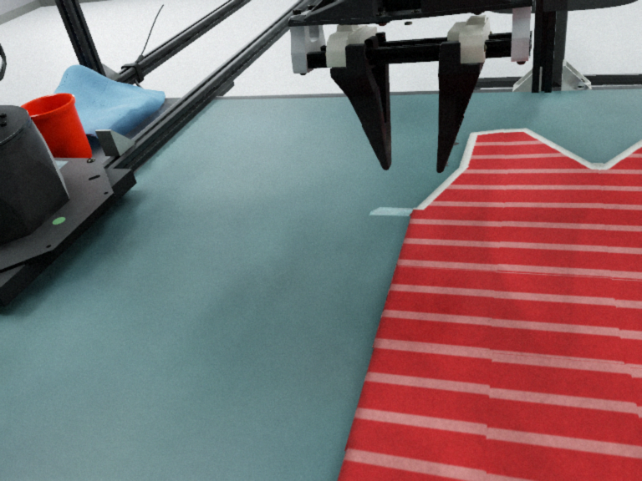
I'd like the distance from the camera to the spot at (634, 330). 342 mm
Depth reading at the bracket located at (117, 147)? 614 mm
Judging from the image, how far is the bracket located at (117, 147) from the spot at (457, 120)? 373 mm
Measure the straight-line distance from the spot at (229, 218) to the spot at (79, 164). 180 mm
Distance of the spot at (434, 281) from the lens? 404 mm
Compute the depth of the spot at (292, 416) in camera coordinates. 336 mm
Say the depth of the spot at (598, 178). 475 mm
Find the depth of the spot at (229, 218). 523 mm
